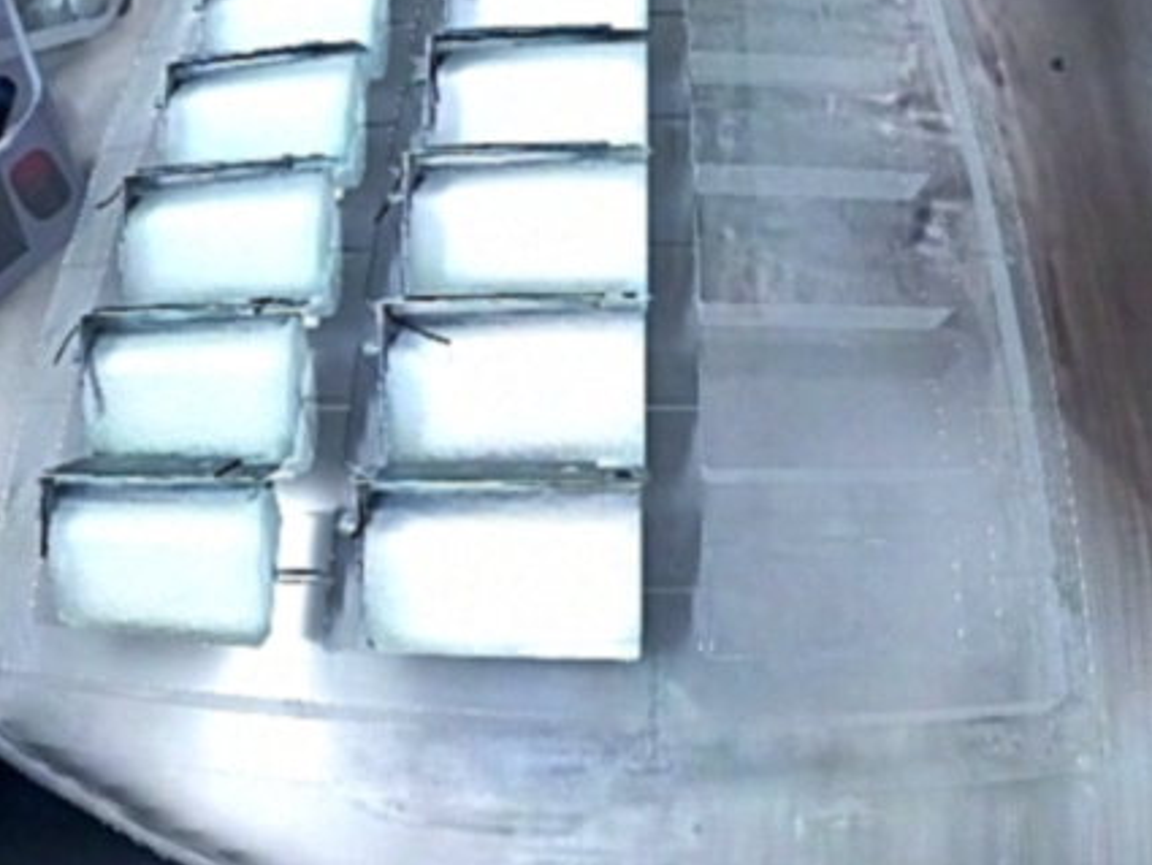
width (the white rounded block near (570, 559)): 0.048 metres.
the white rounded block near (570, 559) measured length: 0.068 metres.
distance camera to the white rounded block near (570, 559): 0.212 metres.
